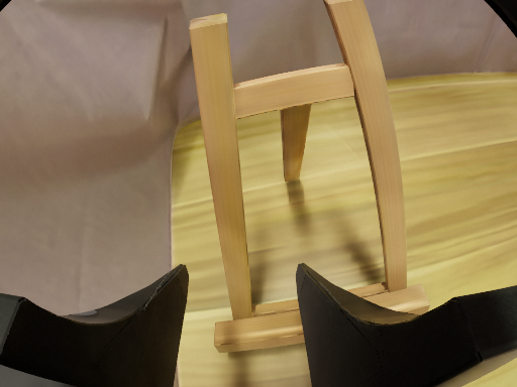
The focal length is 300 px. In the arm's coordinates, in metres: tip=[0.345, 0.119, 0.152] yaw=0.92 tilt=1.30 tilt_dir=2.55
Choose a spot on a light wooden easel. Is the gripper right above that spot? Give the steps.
Light wooden easel: at (248, 101)
Spot straight below the gripper: (273, 307)
Error right in the image ≈ 0.012 m (measured parallel to the ground, though from here the point appears left of the landing spot)
Error up in the image ≈ 0.070 m
Image right, in the arm's axes = (cos(yaw), sin(yaw)) = (cos(0.92), sin(0.92)) = (0.606, 0.796)
Image up, in the arm's axes = (-sin(yaw), cos(yaw)) = (-0.796, 0.606)
Move = error right * image right + error up * image up = 0.012 * (0.606, 0.796) + 0.070 * (-0.796, 0.606) = (-0.048, 0.052) m
New position = tip + move = (0.345, 0.119) + (-0.048, 0.052) = (0.297, 0.171) m
Length of the move = sqrt((-0.048)^2 + 0.052^2) = 0.071 m
Lined up (within 0.02 m)? 0.071 >= 0.02, so no
